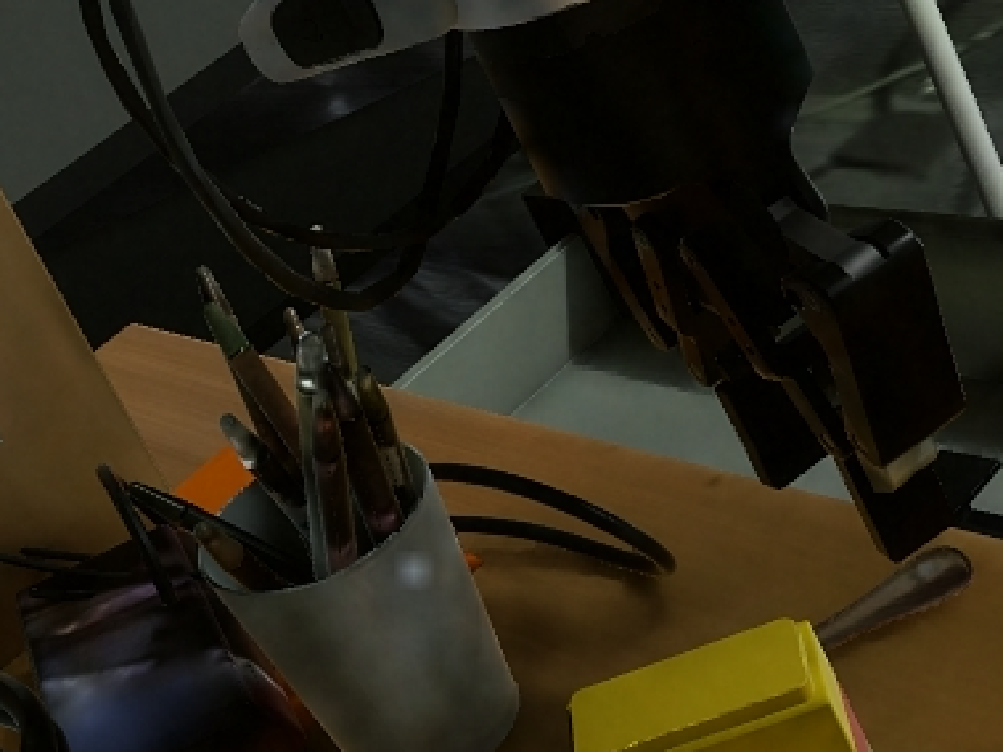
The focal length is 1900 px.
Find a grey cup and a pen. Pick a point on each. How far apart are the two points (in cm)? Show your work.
Grey cup: pixel (427, 703), depth ≈ 55.6 cm
Pen: pixel (379, 496), depth ≈ 53.4 cm
Gap across the image ≈ 6.6 cm
Depth gap = 55.6 - 53.4 = 2.2 cm
Straight-line distance = sqrt(gap across the image^2 + depth gap^2) = sqrt(6.6^2 + 2.2^2) = 7.0 cm
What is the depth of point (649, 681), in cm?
46.3
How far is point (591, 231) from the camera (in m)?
0.552
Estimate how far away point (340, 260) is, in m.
1.527
